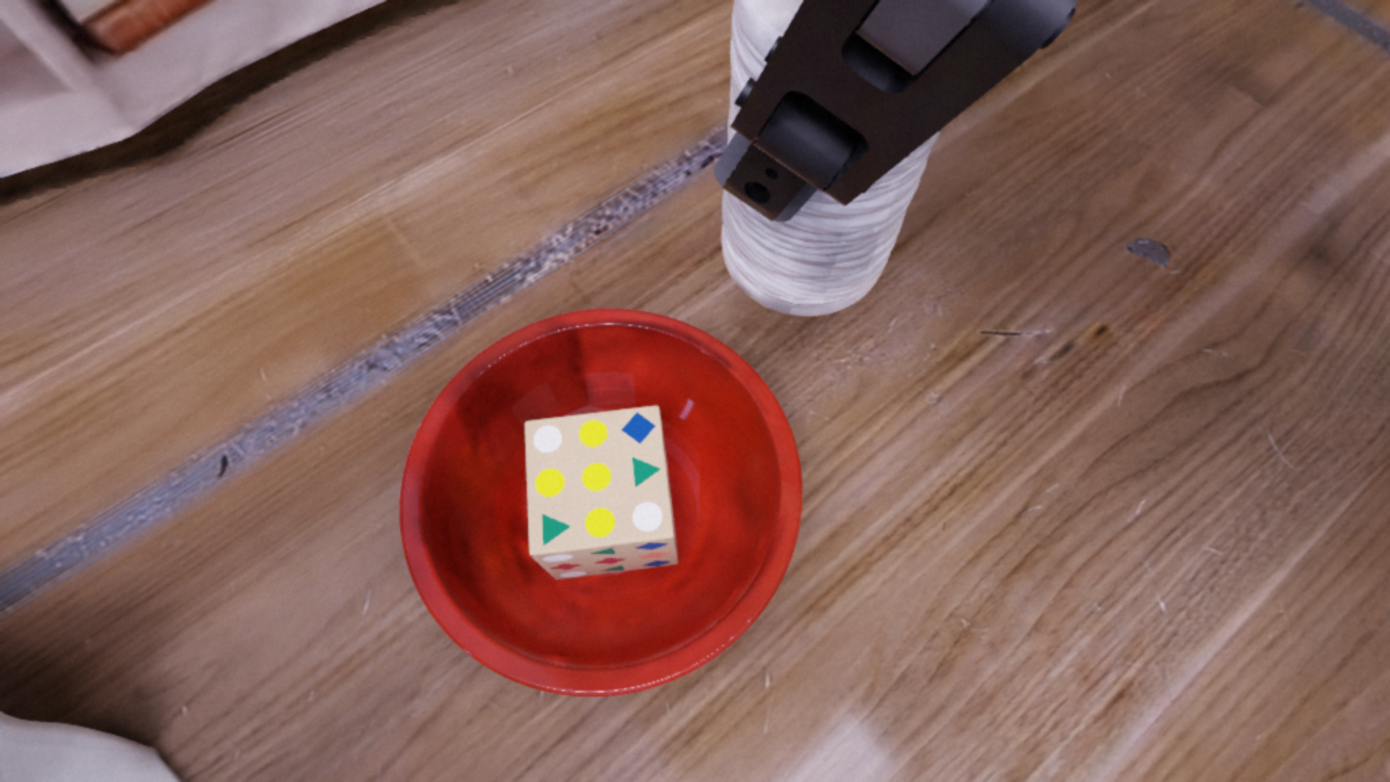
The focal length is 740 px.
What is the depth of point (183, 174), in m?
0.435
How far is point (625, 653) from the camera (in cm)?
30.2
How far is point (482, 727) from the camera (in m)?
0.315
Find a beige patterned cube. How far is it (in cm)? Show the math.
Position in the image: (600, 490)
Edge pixels: (526, 502), (668, 484)
Span in pixels = sqrt((668 - 526)**2 + (502 - 484)**2) = 143 px
Actual span ~ 5.6 cm
Distance = focal length * actual span / span in pixels = 740 * 5.6 / 143 = 29.0 cm
